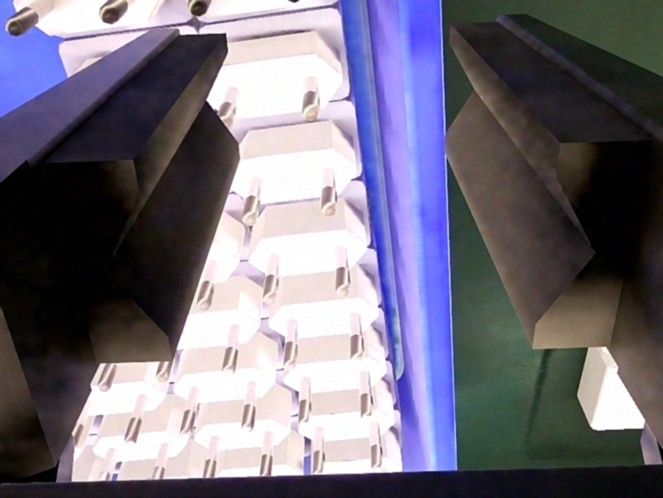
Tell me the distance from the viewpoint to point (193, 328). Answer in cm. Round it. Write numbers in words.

twenty centimetres

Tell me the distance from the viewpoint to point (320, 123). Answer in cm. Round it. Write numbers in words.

eighteen centimetres

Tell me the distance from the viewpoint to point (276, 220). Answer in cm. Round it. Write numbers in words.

nineteen centimetres

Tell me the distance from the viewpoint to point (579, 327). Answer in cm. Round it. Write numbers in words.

six centimetres

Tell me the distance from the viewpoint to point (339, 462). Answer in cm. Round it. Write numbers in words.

twenty-four centimetres

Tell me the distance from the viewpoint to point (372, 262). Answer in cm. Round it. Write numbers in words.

twenty-one centimetres

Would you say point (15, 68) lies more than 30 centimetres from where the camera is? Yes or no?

no

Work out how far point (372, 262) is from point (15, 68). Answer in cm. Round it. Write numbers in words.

thirteen centimetres

